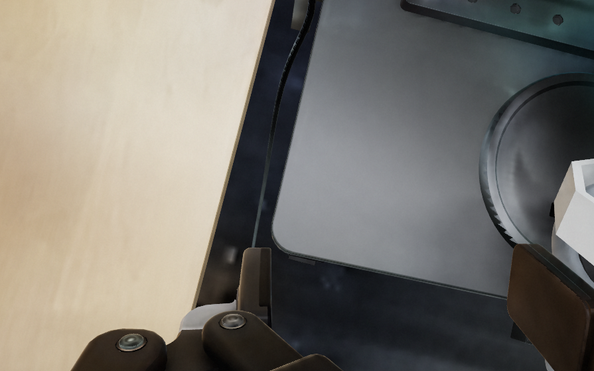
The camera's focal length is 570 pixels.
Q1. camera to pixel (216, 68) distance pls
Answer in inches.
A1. About 13 inches from the camera.

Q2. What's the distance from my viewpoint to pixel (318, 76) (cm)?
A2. It's roughly 32 centimeters from the lens.

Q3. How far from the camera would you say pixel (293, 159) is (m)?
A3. 0.31 meters or so.

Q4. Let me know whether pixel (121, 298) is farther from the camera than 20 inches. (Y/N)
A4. N

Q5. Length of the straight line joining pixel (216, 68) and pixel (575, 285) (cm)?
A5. About 24 centimeters.

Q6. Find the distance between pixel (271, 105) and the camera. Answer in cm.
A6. 108 centimeters, roughly.

